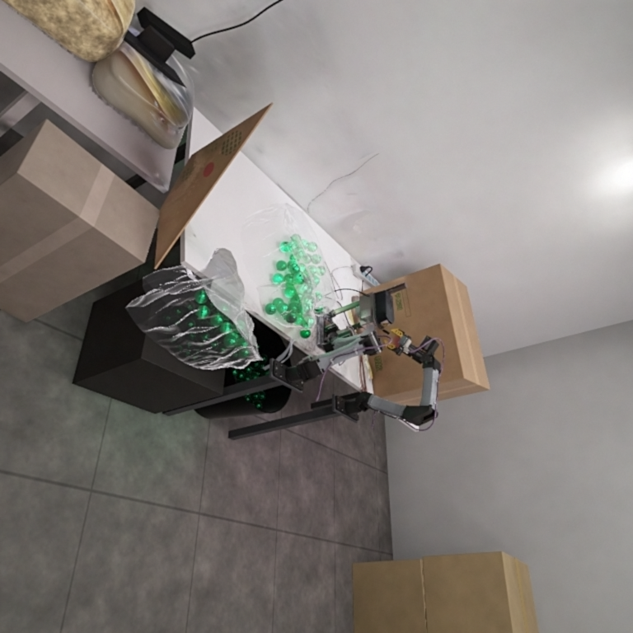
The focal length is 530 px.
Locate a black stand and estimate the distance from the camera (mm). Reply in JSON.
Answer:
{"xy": [151, 49], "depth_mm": 1828}

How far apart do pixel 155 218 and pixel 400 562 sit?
2.625 m

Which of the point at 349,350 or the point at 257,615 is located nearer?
the point at 349,350

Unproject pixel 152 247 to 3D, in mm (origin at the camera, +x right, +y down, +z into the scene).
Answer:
(-650, -273, 2094)

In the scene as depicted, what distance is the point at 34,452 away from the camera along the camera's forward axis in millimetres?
1984

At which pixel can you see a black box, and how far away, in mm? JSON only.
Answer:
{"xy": [107, 363], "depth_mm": 2093}

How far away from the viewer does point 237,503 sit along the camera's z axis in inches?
109.66

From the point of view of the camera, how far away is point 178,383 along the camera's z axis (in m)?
2.181

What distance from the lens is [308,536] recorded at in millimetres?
3198

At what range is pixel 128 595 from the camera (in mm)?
2131

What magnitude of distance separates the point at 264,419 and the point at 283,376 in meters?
1.100

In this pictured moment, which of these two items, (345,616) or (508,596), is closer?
(508,596)

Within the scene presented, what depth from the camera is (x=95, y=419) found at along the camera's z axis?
2.235 metres

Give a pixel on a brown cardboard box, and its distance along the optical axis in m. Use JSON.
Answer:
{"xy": [51, 194], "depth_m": 1.521}

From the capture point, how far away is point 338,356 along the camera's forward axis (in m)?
2.098

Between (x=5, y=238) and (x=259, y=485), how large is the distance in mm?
1878

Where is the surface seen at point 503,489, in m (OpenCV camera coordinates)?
(1.316, 1.217, 3.713)

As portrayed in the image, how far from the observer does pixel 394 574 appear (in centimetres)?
329.8

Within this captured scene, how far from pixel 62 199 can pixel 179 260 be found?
55.23 inches
